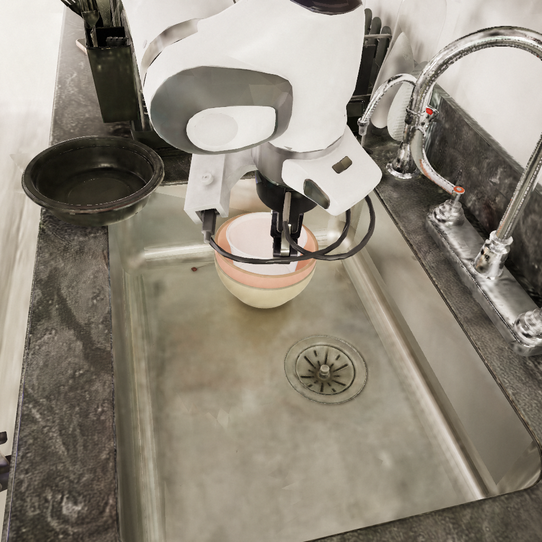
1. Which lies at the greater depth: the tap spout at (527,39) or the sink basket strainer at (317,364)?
It's the sink basket strainer.
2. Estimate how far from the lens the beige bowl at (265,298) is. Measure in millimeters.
741 mm, roughly.
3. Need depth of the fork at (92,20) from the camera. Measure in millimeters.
761 mm, roughly.
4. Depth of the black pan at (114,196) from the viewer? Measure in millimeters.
It's about 737 mm away.
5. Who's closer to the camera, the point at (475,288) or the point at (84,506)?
The point at (84,506) is closest.
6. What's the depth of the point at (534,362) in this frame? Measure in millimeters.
Roughly 575 mm.
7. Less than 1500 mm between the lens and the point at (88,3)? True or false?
True.
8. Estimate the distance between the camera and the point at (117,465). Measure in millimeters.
About 465 mm from the camera.
